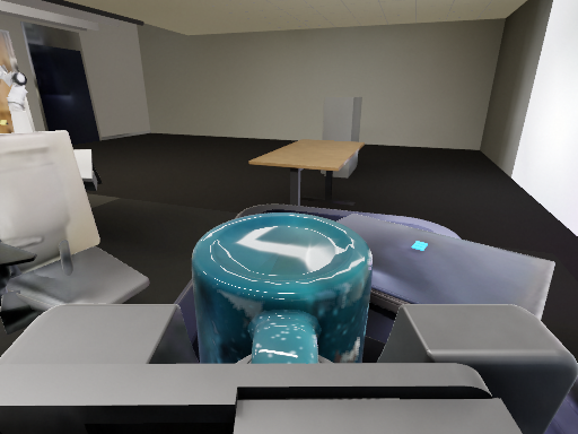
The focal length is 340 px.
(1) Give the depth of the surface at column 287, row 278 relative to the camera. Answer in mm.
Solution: 155
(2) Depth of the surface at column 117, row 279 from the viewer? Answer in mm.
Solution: 1480
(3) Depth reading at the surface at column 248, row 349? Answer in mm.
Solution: 152
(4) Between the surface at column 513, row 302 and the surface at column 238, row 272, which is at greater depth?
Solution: surface at column 513, row 302
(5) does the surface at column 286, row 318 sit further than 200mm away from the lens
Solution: Nope
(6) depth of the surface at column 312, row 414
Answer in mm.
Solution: 35
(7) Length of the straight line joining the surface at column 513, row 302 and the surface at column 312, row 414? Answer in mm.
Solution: 406
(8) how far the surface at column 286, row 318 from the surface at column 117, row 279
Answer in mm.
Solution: 1552
